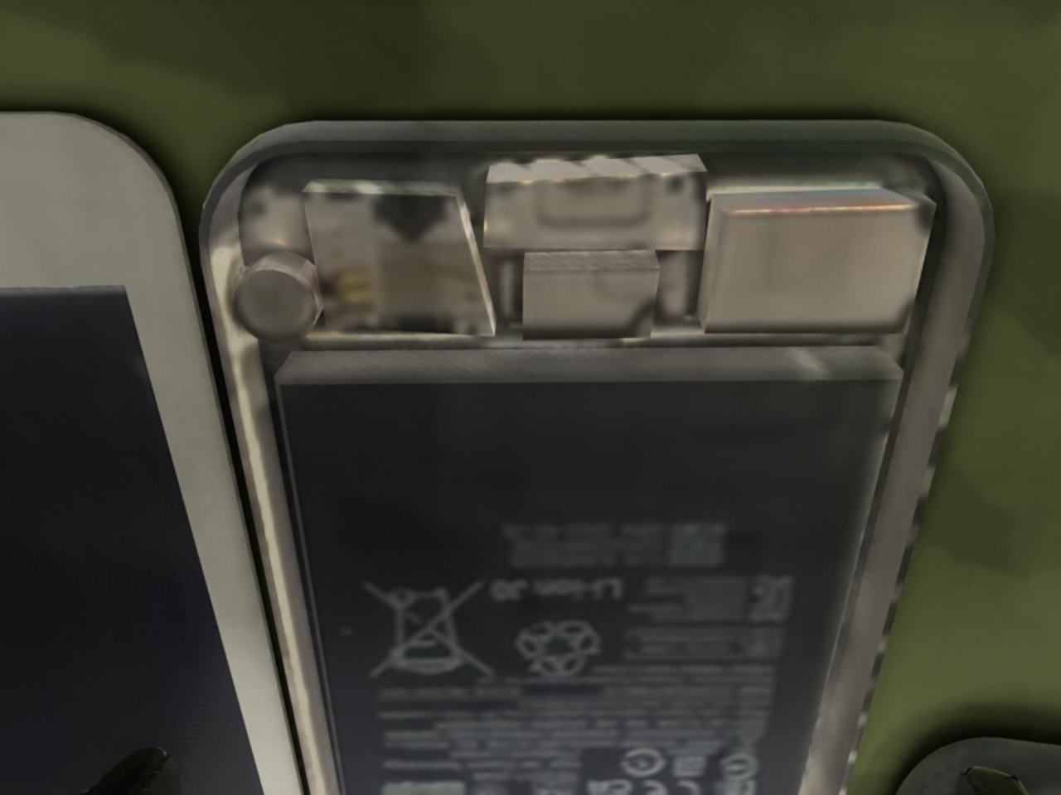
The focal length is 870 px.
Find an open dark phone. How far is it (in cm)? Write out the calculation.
Position in the image: (644, 326)
Edges: (241, 457), (938, 457)
Apparent size = 938 - 241 = 697 px
Actual size ~ 7.4 cm
Distance from the camera = focal length * actual size / apparent size = 870 * 7.4 / 697 = 9.2 cm
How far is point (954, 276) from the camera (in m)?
0.082
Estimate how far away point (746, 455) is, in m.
0.088
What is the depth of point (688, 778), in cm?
11.3
